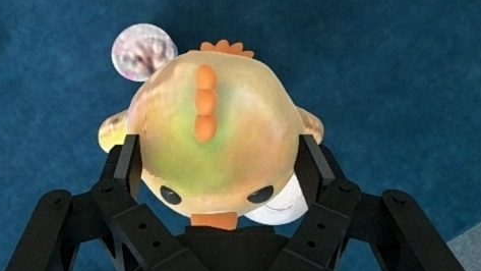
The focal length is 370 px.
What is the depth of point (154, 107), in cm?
16.7
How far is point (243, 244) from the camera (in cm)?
12.1
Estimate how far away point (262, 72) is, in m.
0.170
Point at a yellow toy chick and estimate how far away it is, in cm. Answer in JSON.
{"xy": [222, 94], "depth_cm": 15.7}
